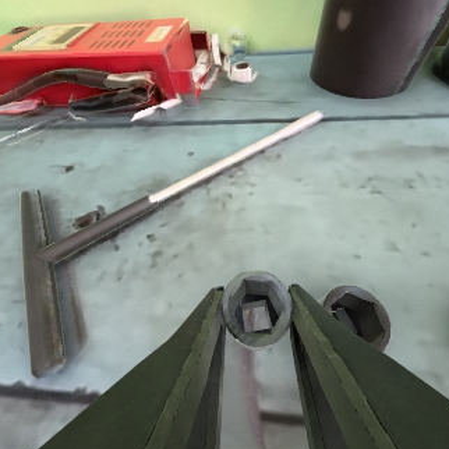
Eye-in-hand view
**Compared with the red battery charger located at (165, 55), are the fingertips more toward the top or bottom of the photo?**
bottom

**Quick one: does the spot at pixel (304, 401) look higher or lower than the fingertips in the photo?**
lower

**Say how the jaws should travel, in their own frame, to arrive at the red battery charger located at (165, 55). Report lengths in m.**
0.09 m to the left / 0.13 m up / 0.20 m forward

